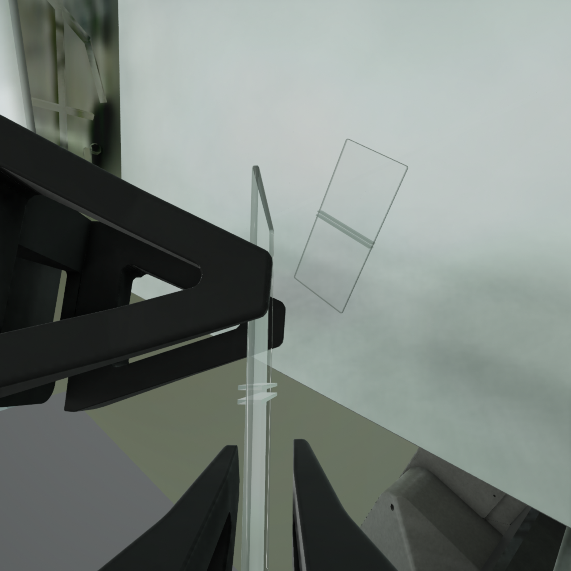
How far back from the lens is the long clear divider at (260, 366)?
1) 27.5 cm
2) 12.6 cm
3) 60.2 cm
2
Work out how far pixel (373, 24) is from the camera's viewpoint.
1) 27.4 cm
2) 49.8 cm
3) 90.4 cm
1
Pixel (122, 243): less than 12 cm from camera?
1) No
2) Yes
1
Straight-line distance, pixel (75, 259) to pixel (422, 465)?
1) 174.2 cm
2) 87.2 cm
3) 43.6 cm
2
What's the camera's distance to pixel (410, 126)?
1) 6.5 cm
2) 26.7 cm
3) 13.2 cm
2
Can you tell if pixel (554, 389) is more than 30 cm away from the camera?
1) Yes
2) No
2
